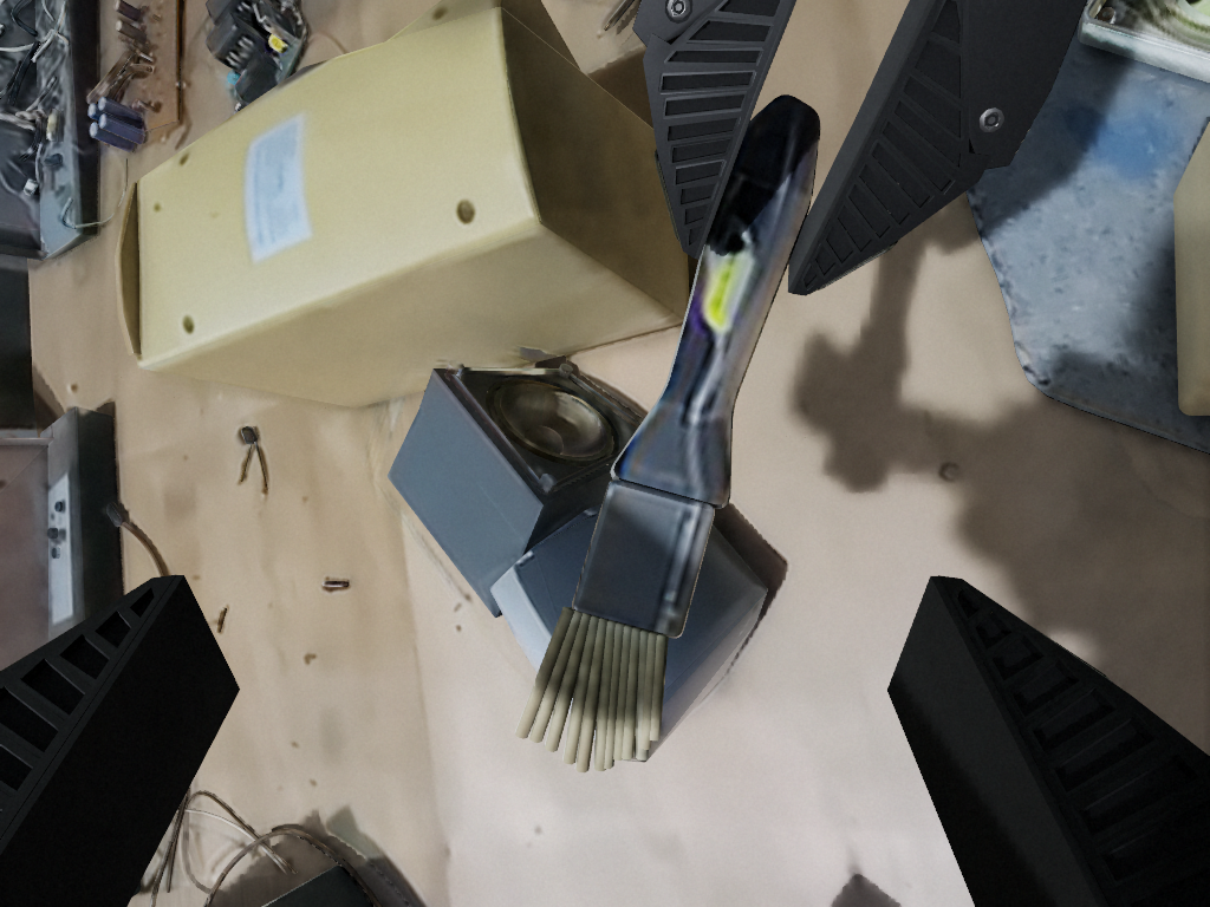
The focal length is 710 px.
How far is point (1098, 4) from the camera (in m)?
0.29
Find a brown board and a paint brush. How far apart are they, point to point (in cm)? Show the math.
Brown board: pixel (136, 67), depth ≈ 66.8 cm
Paint brush: pixel (644, 565), depth ≈ 16.5 cm
Difference in the image plane ≈ 59.4 cm
Depth difference = 66.8 − 16.5 = 50.3 cm
Total distance = √(difference in the image plane² + depth difference²) = √(59.4² + 50.3²) = 77.8 cm
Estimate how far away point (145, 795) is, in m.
0.10
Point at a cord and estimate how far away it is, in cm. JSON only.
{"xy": [324, 847], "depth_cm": 49.0}
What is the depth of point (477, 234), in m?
0.27
